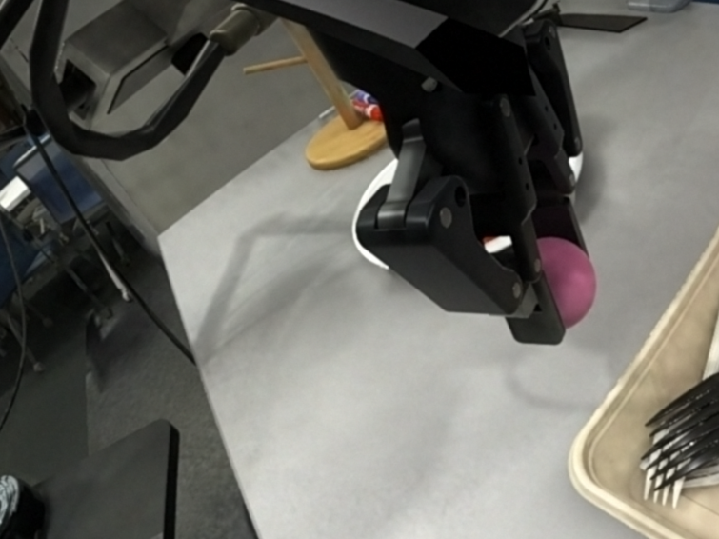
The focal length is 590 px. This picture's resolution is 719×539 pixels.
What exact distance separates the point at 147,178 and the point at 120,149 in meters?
1.39

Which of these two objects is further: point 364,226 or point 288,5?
point 364,226

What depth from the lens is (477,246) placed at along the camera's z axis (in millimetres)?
168

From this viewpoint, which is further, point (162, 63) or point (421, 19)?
point (162, 63)

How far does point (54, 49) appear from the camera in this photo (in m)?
0.08

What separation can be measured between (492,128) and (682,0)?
67.2cm

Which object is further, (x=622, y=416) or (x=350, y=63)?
(x=622, y=416)

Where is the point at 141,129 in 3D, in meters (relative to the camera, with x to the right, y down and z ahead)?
(-0.041, -0.027, 0.105)

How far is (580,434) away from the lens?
26.0cm

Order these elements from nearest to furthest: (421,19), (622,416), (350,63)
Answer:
1. (421,19)
2. (350,63)
3. (622,416)

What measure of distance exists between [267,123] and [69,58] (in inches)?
53.27

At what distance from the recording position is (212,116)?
55.28 inches

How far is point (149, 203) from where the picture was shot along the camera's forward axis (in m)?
1.42

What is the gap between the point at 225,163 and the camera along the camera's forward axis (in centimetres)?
146.2

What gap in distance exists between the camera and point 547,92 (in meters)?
0.23

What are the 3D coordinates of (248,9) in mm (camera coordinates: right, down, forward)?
(-24, -57, 119)

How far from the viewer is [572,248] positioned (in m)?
0.23

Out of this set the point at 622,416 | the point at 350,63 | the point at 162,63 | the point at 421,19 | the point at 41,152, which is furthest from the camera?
the point at 41,152

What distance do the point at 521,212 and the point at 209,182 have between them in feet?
4.48

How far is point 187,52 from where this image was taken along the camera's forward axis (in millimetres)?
191

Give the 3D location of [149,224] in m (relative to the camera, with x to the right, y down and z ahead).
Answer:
(-0.528, -0.118, 1.415)

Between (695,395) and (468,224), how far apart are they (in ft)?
0.60

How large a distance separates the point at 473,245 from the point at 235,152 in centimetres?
137.4
